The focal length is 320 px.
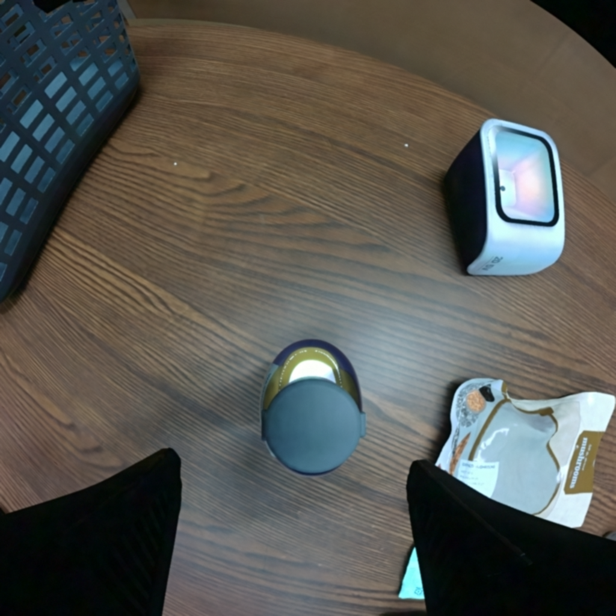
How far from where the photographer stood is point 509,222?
8.22 inches

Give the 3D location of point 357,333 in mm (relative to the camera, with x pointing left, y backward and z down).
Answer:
(-40, -256, 21)

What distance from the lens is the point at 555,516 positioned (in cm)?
20.1

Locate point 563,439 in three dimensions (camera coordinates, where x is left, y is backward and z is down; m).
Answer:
(-0.239, -0.213, 0.123)

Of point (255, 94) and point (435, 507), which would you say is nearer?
point (435, 507)

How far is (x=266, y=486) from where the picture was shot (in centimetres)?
23.2

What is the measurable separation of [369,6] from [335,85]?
113 mm

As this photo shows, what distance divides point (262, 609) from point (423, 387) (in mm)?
264

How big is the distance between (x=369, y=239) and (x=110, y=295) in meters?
0.24

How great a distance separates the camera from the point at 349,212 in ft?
0.91

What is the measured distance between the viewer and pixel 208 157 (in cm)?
28.9

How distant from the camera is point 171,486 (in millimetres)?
79

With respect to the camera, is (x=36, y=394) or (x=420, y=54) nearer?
(x=36, y=394)

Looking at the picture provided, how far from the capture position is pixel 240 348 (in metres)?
0.25

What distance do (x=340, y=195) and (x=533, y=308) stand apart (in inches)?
8.62

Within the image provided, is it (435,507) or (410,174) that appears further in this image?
(410,174)

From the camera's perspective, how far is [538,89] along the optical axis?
0.765 ft
